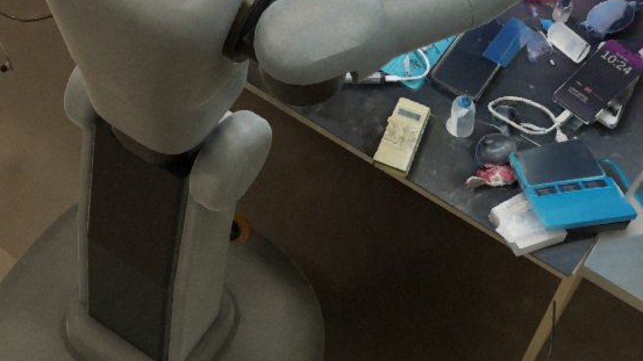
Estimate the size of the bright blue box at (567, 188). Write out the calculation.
True size ~ 14.7 cm
Opposite edges: (537, 146), (599, 231)
Apparent size = sqrt((599 - 537)**2 + (231 - 146)**2) = 105 px
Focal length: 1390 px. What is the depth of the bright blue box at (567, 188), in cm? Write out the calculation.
Depth = focal length * true size / apparent size = 1390 * 14.7 / 105 = 194.6 cm
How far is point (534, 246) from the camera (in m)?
1.946
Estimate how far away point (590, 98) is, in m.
2.070
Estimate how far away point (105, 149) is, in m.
1.930
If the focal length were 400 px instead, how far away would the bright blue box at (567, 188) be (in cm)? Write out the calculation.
Depth = focal length * true size / apparent size = 400 * 14.7 / 105 = 56.0 cm
